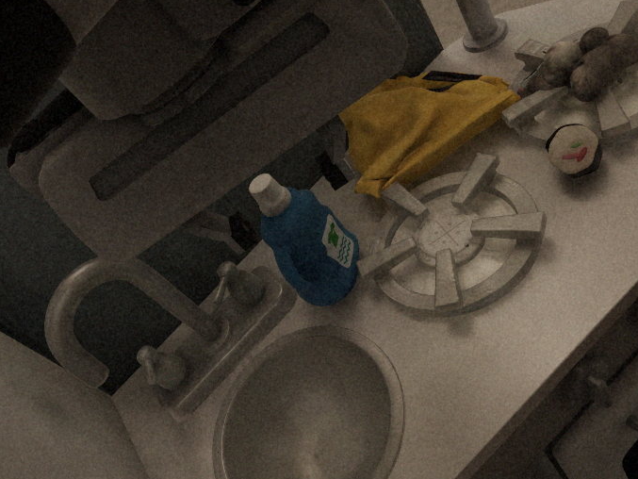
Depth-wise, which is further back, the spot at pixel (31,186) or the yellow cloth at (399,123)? the yellow cloth at (399,123)
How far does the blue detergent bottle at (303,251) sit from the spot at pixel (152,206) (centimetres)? 15.2 cm
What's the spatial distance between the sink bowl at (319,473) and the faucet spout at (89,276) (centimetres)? 23.7 cm
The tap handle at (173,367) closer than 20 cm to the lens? no
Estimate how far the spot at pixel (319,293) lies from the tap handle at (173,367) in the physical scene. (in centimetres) 14.2 cm
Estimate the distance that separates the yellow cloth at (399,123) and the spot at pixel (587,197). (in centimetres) 15.9 cm
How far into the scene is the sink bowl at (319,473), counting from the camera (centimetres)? 46.9 cm
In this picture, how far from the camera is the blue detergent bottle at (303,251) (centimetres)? 43.8 cm
